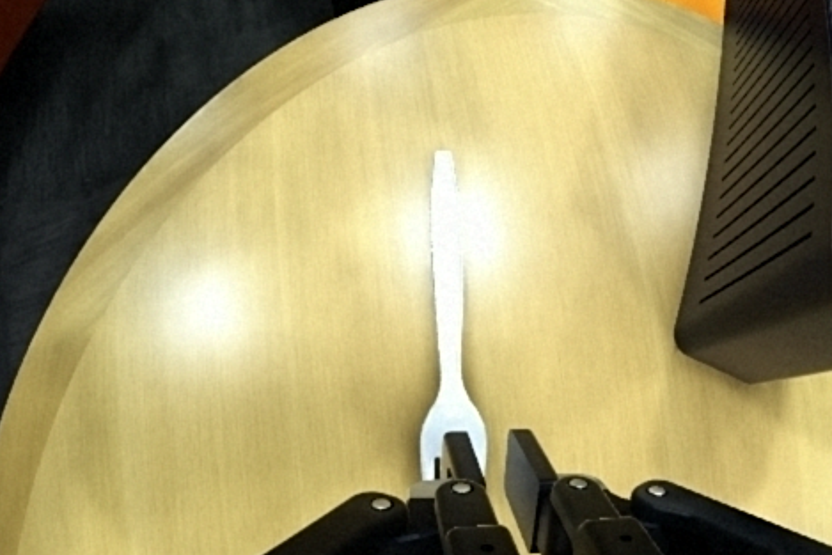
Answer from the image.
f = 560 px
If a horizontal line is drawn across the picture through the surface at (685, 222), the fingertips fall below it.
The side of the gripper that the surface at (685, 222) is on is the right.
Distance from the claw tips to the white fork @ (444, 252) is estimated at 9.2 centimetres.
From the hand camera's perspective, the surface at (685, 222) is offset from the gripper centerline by 7.5 centimetres up.
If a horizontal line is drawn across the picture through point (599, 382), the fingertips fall below it.
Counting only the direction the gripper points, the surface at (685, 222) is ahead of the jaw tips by 8.0 centimetres.
